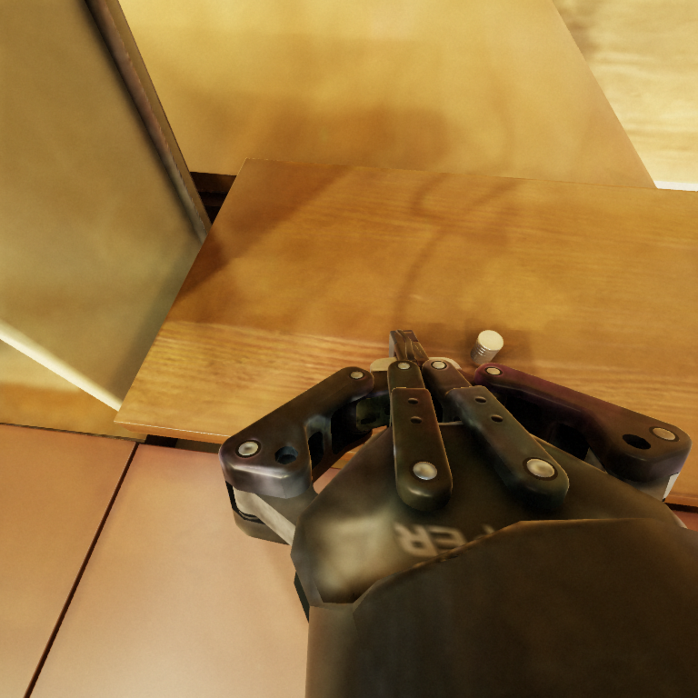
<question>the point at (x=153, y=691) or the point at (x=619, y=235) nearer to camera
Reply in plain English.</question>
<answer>Between the point at (x=153, y=691) and the point at (x=619, y=235), the lens is nearest to the point at (x=153, y=691).</answer>
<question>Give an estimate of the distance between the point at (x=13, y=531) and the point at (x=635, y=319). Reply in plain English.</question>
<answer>The point at (x=13, y=531) and the point at (x=635, y=319) are 336 millimetres apart.</answer>
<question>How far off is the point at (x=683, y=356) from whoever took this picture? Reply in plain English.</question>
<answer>From the viewpoint of this photo, the point at (x=683, y=356) is 179 millimetres away.</answer>
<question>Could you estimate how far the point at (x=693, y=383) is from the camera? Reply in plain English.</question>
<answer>The distance between the lens and the point at (x=693, y=383) is 171 millimetres.</answer>
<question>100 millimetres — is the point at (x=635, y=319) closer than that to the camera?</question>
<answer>no</answer>
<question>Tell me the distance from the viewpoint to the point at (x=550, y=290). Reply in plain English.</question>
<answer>The point at (x=550, y=290) is at a depth of 202 millimetres.</answer>
